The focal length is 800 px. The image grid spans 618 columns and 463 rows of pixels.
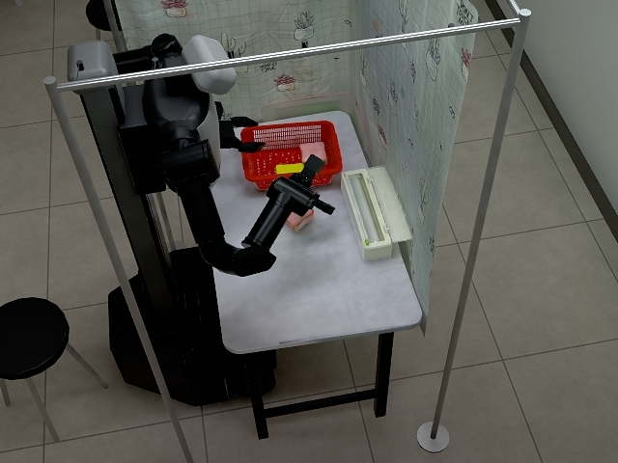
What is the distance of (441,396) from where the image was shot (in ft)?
8.825

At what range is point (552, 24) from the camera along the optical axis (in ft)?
12.546

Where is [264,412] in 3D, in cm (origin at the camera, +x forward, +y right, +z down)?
(282.1, -15.9, 64.1)

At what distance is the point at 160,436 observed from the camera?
300.9 centimetres

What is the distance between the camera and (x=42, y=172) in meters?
3.887

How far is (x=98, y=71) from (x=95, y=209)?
0.526 m

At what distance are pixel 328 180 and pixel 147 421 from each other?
117.1cm

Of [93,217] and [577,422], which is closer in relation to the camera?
[577,422]

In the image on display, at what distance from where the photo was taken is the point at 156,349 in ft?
9.588

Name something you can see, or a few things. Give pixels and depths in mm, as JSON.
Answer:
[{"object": "red basket", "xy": [329, 140], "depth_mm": 2809}, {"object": "white wrap dispenser", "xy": [391, 206], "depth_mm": 2618}]

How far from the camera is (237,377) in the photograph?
2984 mm

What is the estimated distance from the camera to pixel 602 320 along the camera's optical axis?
10.719 feet

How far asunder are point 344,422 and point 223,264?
112.9 centimetres

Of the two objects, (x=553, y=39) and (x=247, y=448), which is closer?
(x=247, y=448)

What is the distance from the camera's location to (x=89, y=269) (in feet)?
11.512

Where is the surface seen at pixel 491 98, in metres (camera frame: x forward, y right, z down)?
(4.118, 0.941, -0.686)

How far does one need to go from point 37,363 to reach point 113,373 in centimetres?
52.0

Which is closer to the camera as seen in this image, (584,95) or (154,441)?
(154,441)
